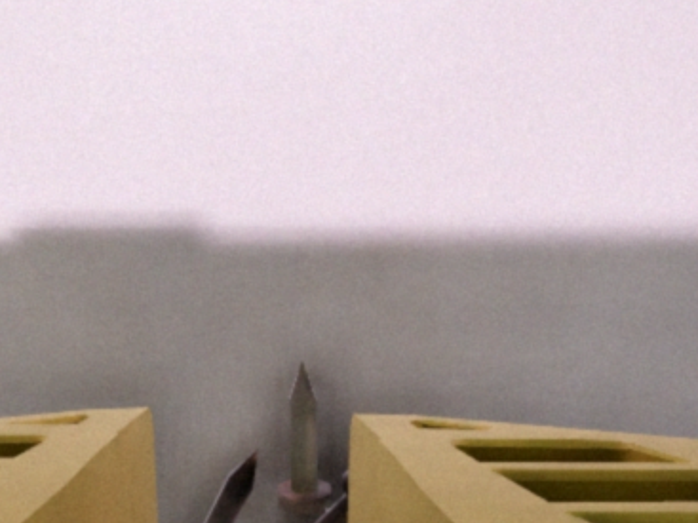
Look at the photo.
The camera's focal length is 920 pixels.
Relative to the camera, the spot at pixel x=259, y=128 sits at a depth of 88 millimeters.
The distance from the spot at pixel x=421, y=392 to the nail at x=299, y=493 is 16 millimeters.
From the look of it, the nail at x=299, y=493 is 96 millimeters from the camera.
Measured in 3D, the distance from the spot at pixel x=75, y=185 to the spot at pixel x=651, y=333 is 60 millimeters.
In this image, the depth of the spot at pixel x=271, y=59 is roughly 86 millimeters.
The z-distance from the camera to the spot at pixel x=421, y=392 is 98 millimeters.
From where the picture was taken, the spot at pixel x=651, y=333 is about 98 millimeters away.
